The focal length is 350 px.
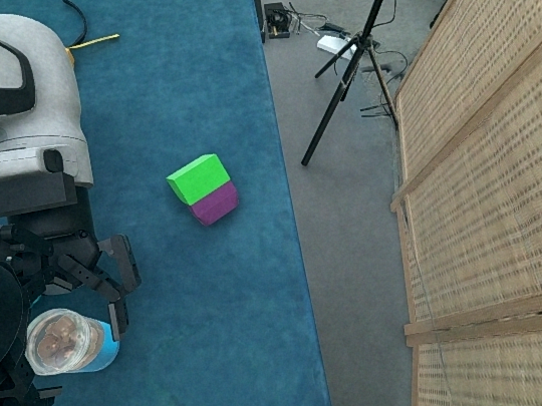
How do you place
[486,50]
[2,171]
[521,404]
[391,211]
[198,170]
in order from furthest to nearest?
[391,211], [486,50], [521,404], [198,170], [2,171]

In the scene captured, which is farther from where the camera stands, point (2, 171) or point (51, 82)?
point (51, 82)

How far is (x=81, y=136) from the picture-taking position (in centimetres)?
36.0

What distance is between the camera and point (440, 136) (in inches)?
42.80

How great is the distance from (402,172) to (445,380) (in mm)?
696

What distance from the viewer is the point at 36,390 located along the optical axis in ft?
0.822

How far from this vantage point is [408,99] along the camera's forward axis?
1377 mm

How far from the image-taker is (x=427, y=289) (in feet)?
3.569

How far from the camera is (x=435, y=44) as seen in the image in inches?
47.32

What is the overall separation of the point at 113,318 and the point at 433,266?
95.8 centimetres

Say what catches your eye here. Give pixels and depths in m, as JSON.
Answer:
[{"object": "tripod stand", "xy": [362, 36], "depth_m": 1.078}, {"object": "jar", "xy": [96, 357], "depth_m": 0.343}, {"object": "purple brick", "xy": [209, 211], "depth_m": 0.446}]

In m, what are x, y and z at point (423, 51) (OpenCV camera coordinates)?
(0.556, -0.560, 1.290)

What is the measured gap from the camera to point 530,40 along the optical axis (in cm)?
74.8

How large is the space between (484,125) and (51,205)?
3.140ft

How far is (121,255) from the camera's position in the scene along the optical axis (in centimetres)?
35.1

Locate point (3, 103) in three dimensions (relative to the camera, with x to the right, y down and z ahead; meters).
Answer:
(-0.229, -0.085, 0.287)

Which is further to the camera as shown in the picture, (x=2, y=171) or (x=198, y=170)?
(x=198, y=170)

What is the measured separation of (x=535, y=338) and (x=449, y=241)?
337 millimetres
